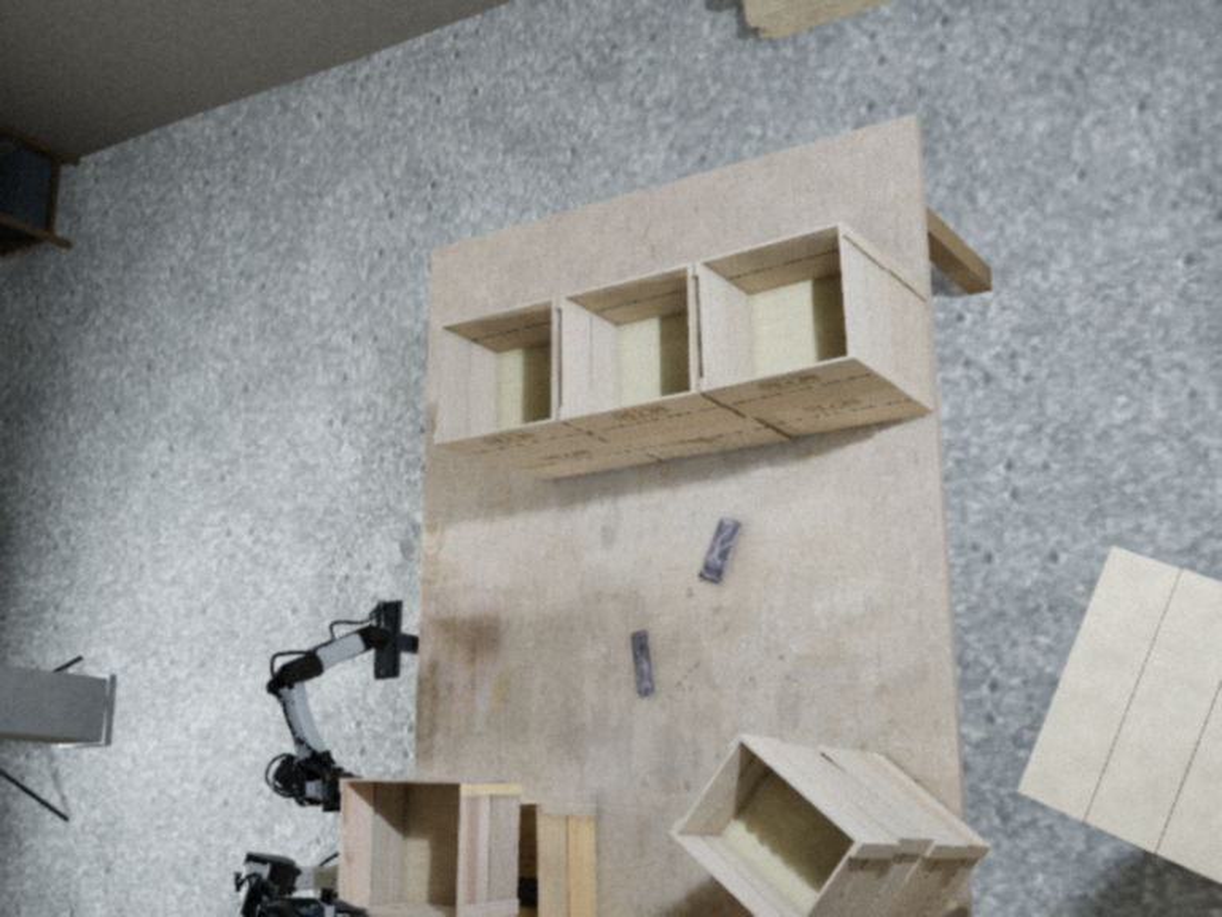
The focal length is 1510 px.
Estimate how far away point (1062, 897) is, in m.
3.772
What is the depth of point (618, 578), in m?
3.751
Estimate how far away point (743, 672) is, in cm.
350.5
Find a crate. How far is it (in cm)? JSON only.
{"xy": [656, 374], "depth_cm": 353.9}
